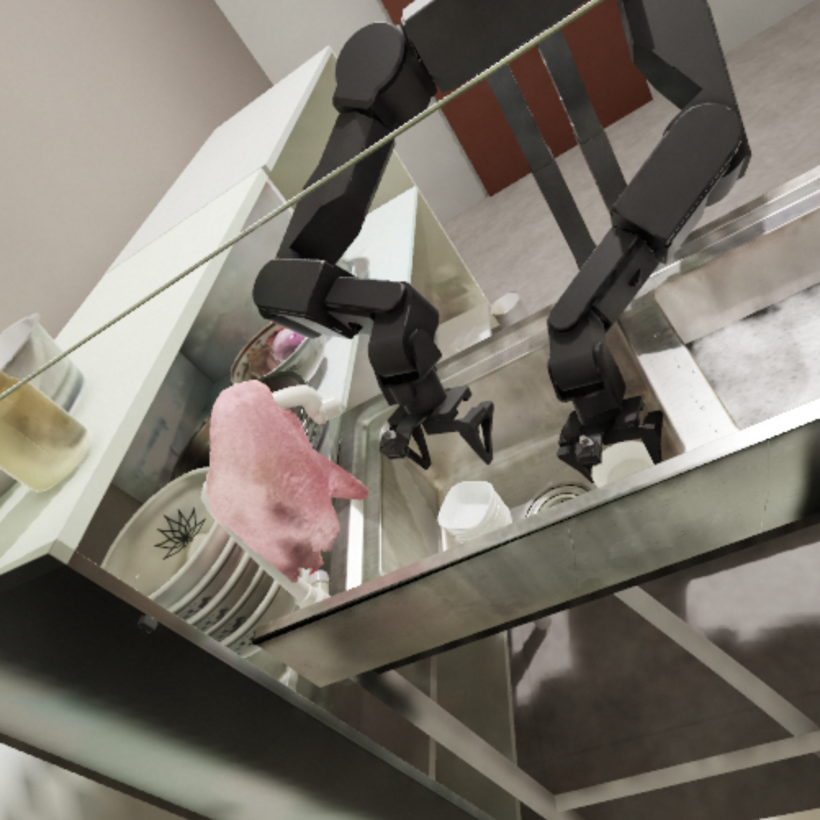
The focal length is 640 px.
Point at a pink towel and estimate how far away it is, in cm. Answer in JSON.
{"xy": [275, 496], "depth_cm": 63.3}
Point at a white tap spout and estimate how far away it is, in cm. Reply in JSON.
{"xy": [331, 408], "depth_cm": 67.3}
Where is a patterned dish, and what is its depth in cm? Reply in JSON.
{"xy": [249, 601], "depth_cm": 74.3}
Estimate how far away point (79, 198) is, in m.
1.42
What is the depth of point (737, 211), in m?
0.89
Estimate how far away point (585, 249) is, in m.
1.27
